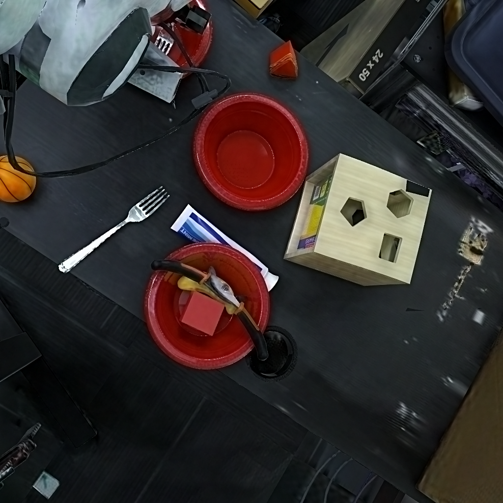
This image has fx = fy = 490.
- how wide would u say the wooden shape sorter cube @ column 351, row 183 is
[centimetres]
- 20 centimetres
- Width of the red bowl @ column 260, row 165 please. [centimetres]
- 17 centimetres
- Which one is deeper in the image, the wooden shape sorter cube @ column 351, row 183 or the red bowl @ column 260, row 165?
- the red bowl
